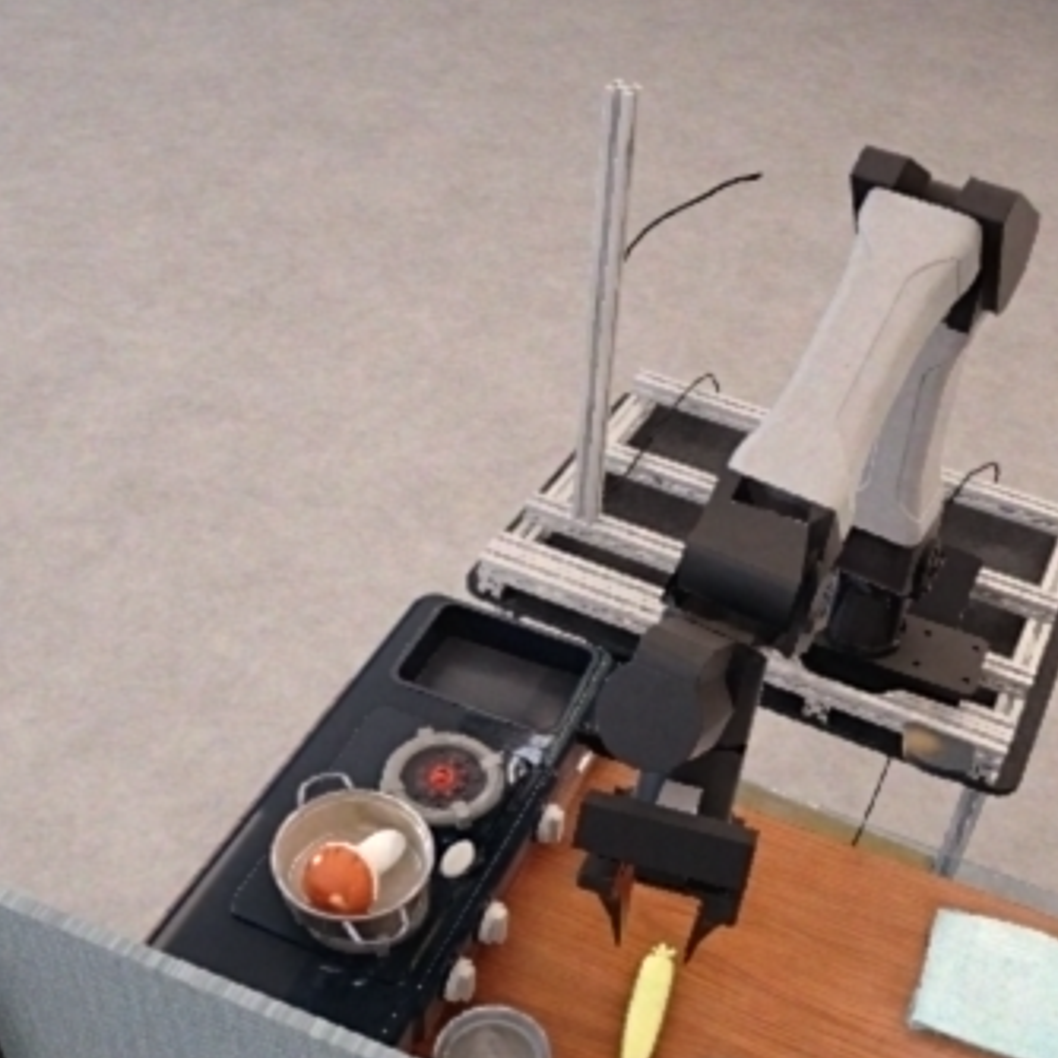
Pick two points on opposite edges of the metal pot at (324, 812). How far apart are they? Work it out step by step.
Real span ≈ 10.0 cm
Edge pixels: (278, 830), (421, 893)
Span in pixels = √((421 - 278)² + (893 - 830)²) = 156 px
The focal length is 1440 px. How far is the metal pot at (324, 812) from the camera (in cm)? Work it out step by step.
Distance from the camera = focal length × real span / span in pixels = 1440 × 10.0 / 156 = 92.3 cm
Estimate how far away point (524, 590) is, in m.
1.248
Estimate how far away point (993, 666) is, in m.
1.170
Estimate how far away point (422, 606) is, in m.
1.104
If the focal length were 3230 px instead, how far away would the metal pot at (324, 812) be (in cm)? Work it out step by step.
Distance from the camera = focal length × real span / span in pixels = 3230 × 10.0 / 156 = 207.1 cm
